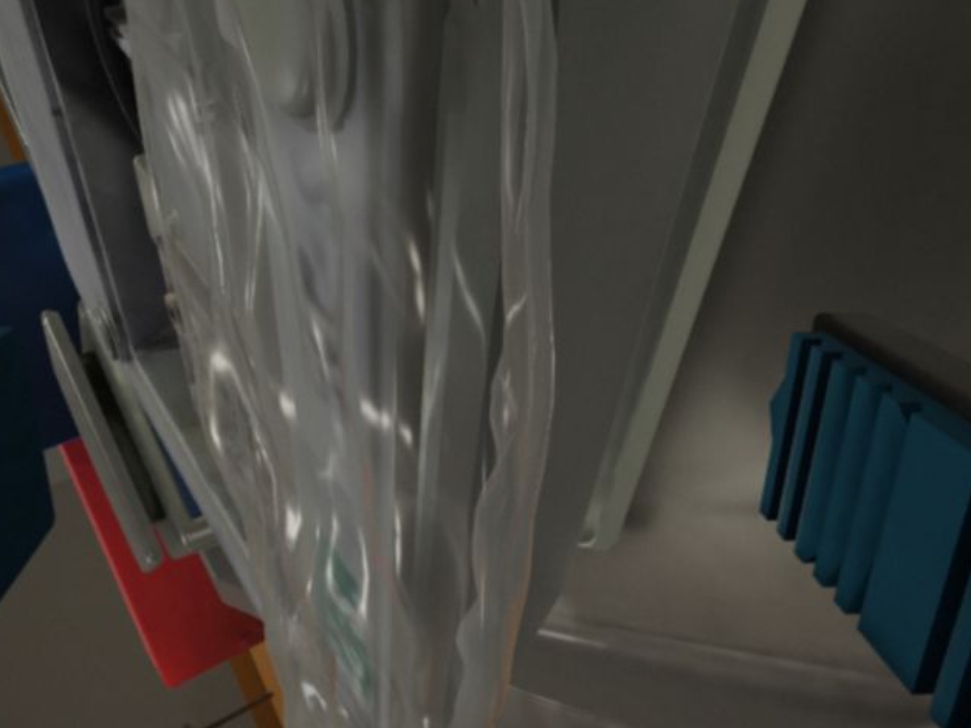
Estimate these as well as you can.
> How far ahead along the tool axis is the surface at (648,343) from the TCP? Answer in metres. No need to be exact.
about 0.14 metres
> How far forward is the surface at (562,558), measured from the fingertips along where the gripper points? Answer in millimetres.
about 120 millimetres
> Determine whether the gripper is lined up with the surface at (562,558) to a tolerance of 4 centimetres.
no
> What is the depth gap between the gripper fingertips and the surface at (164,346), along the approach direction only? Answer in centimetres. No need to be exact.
about 24 centimetres
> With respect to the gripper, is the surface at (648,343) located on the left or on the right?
right
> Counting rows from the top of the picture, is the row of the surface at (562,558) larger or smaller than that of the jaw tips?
larger
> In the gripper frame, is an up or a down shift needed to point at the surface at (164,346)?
down
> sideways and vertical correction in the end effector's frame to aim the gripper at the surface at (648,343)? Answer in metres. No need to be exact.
right by 0.07 metres and down by 0.04 metres
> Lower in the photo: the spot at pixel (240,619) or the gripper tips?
the spot at pixel (240,619)
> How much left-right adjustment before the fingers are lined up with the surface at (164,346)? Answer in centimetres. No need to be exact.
left by 9 centimetres
